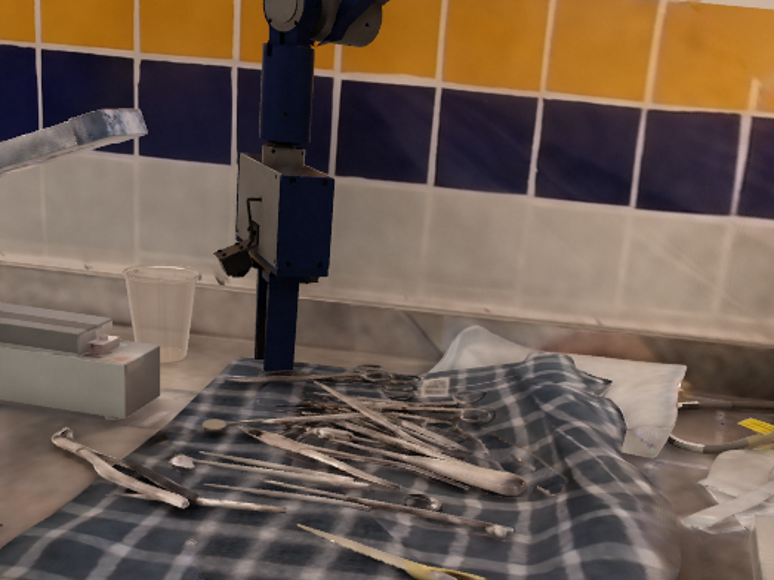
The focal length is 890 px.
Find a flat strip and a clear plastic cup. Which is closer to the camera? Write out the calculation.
Flat strip: pixel (722, 511), depth: about 66.3 cm
Clear plastic cup: pixel (166, 317), depth: about 85.6 cm
Comparison: 66.3 < 85.6
Closer: flat strip
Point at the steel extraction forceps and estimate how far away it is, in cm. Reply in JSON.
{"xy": [104, 468], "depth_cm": 62.6}
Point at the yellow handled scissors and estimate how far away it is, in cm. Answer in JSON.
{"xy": [443, 576], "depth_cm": 53.0}
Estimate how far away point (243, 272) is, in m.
0.783
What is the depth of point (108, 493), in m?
0.605
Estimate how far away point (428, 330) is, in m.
0.946
